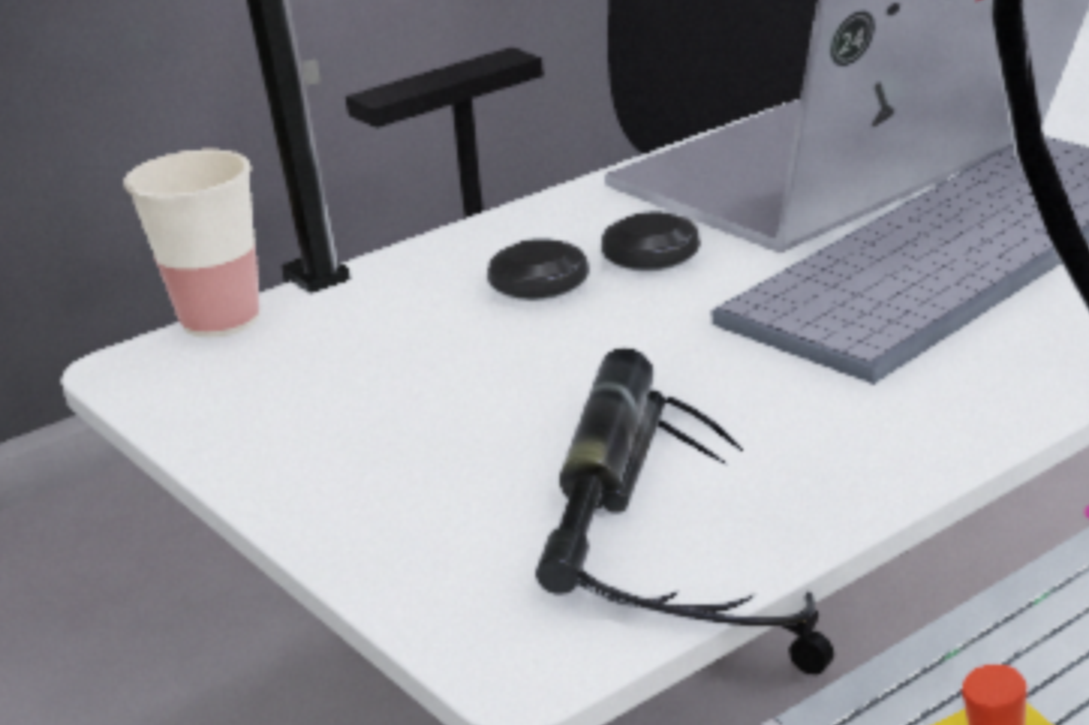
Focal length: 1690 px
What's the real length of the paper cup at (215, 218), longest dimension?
Approximately 0.14 m.

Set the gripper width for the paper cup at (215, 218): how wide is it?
Approximately 0.08 m.

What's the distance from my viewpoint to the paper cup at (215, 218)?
Approximately 1.24 m.

